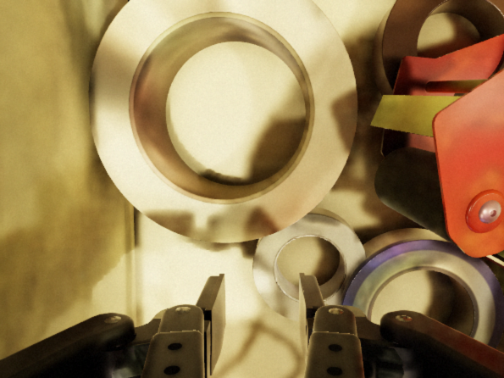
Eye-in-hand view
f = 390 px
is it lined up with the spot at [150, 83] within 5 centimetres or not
no

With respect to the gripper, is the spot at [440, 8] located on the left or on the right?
right

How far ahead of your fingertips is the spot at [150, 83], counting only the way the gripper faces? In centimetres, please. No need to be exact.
3

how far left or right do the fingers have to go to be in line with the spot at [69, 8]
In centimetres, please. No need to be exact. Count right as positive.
-7

